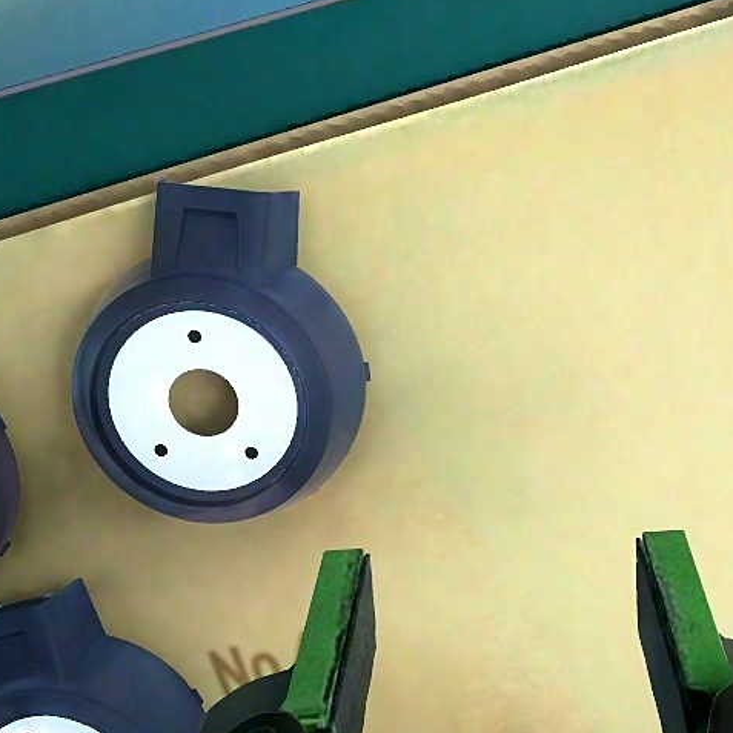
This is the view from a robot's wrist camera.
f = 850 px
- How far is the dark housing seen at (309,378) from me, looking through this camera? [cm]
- It's roughly 26.0cm from the lens.
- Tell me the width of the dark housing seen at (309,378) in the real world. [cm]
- 8.8cm wide.
